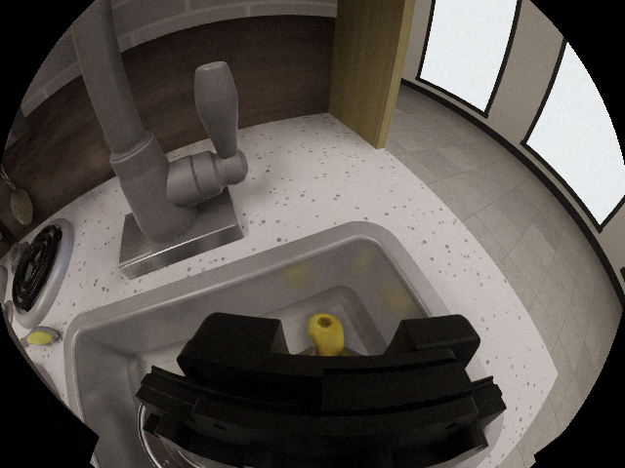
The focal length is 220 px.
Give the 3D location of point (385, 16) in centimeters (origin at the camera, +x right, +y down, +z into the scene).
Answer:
(6.2, -18.5, 11.3)

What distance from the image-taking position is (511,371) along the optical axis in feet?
0.264

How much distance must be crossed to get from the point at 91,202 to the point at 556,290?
1.851 metres

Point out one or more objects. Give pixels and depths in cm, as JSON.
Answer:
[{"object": "tap spout", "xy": [104, 97], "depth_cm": 5.0}, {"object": "yellow handled knife", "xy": [326, 343], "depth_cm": 14.3}, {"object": "tap lever", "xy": [222, 126], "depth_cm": 9.5}]

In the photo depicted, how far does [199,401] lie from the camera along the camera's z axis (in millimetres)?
26

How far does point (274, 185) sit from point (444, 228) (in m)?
0.138

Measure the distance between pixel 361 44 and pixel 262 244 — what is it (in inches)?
8.23

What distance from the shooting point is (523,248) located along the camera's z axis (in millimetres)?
889

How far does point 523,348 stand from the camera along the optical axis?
8.8 centimetres

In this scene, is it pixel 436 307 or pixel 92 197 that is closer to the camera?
pixel 436 307

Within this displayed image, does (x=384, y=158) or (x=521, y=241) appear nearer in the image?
(x=384, y=158)

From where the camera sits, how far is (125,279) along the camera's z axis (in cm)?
11.3

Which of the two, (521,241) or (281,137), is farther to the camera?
(521,241)

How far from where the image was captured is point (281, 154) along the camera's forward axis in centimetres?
19.8

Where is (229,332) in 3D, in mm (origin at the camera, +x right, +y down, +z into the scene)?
(-19, 22, 43)

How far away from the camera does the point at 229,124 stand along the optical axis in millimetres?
96

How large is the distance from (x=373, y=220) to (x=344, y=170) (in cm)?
6.0

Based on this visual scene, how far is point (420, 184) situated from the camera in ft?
0.592
